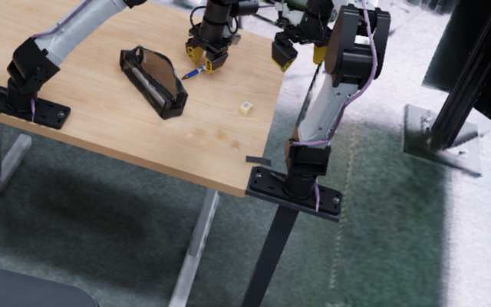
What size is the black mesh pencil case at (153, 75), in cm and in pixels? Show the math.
Actual size ~ 18.9 cm
Opposite edges: (132, 49), (183, 110)
Apparent size = sqrt((183 - 132)**2 + (110 - 49)**2) = 80 px
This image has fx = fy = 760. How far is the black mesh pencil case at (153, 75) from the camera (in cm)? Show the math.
Depth = focal length * actual size / apparent size = 760 * 18.9 / 80 = 179.5 cm
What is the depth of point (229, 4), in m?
1.756
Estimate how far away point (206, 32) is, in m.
1.793
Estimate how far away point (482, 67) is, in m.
2.653
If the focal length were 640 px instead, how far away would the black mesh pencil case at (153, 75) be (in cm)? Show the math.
Depth = focal length * actual size / apparent size = 640 * 18.9 / 80 = 151.2 cm
